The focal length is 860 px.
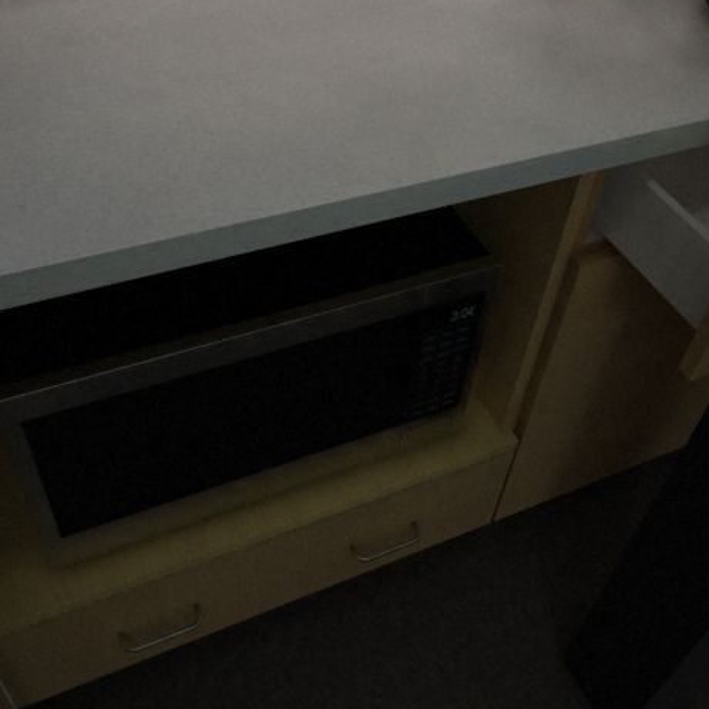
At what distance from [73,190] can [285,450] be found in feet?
1.504

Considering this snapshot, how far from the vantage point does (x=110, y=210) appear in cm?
68.3

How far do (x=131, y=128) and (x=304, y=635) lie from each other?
34.71 inches

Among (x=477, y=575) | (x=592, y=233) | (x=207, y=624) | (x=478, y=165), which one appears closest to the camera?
(x=478, y=165)

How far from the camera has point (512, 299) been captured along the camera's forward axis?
1095 mm

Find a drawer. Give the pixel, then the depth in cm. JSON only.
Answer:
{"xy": [111, 640], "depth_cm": 111.8}

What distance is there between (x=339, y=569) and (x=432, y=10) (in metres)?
0.767

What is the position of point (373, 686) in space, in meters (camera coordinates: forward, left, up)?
(1.309, -0.030, -0.504)

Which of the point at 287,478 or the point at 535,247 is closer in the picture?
the point at 535,247

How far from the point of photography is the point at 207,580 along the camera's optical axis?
111.5 cm

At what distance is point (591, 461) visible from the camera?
1.378 m

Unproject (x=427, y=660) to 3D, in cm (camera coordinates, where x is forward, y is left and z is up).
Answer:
(134.2, -11.4, -47.7)

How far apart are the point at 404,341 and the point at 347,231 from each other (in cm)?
14.3

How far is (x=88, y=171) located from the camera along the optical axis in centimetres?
71.5

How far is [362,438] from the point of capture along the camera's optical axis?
3.649ft

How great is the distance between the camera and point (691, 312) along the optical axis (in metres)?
0.878

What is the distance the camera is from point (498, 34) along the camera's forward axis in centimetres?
93.0

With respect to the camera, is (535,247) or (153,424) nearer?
(153,424)
